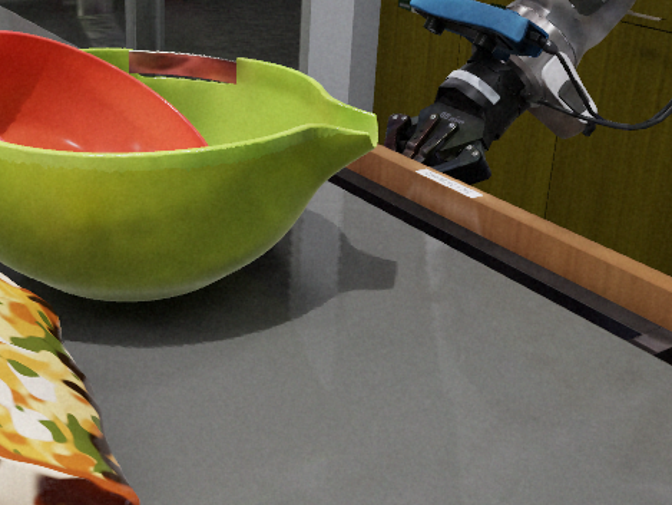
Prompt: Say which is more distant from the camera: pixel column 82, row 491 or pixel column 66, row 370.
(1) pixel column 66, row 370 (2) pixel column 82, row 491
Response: 1

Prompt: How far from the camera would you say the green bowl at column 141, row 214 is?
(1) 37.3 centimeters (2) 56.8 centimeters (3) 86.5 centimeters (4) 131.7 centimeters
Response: 1

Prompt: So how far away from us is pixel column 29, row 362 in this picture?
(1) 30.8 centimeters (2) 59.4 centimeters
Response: 1

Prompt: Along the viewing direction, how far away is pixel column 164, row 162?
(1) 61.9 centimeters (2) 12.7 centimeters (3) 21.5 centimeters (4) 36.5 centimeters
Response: 4

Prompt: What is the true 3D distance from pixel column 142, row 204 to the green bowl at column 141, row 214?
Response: 0.5 centimeters

